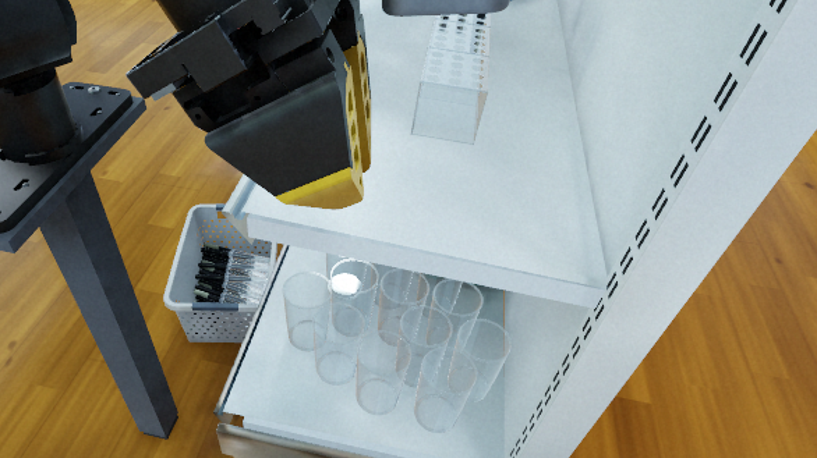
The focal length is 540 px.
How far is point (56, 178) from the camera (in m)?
0.44
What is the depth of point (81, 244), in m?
0.51
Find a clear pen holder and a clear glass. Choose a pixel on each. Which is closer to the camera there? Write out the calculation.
Clear pen holder: at (446, 100), depth ~ 49.8 cm
Clear glass: at (391, 362), depth ~ 69.2 cm
Depths: 49.8 < 69.2
Answer: clear pen holder
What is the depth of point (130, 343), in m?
0.64
